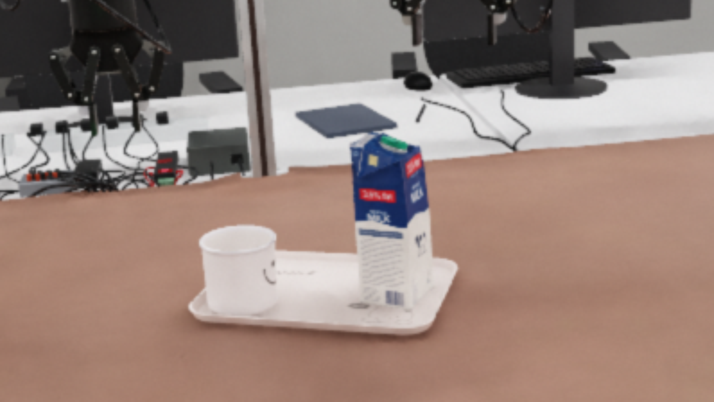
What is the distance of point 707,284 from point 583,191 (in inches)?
15.69

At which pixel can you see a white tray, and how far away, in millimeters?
[307, 293], 1419 millimeters

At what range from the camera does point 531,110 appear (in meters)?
2.30

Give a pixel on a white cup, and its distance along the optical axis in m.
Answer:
[235,271], 1.332 m

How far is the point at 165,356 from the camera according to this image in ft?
4.18

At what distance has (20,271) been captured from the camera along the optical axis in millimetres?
1556

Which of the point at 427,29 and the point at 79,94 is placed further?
the point at 427,29

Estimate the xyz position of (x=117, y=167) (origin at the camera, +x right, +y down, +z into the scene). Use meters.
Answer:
(-0.447, -0.062, 2.059)

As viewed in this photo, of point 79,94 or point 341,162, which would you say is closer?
point 79,94

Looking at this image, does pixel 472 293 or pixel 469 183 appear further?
pixel 469 183

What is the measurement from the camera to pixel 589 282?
141.4cm

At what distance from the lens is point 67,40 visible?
2277 mm

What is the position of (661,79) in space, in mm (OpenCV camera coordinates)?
(677, -270, 2497)

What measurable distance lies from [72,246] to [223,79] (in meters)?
1.49

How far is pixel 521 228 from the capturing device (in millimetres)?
1615

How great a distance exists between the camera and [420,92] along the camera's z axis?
2515 mm

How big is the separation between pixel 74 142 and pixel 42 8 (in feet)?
0.97

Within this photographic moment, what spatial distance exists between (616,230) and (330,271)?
41.7cm

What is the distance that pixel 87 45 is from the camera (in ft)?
4.17
